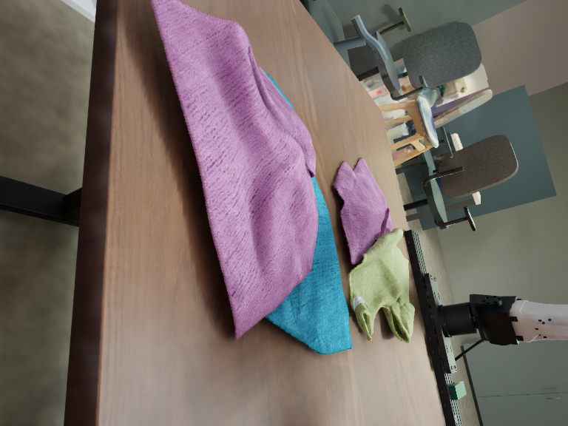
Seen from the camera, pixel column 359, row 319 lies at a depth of 53 cm.
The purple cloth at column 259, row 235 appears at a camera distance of 35 cm.
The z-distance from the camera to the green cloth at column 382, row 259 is 66 cm.
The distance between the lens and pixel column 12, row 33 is 103 cm.
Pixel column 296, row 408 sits 36 cm from the camera.
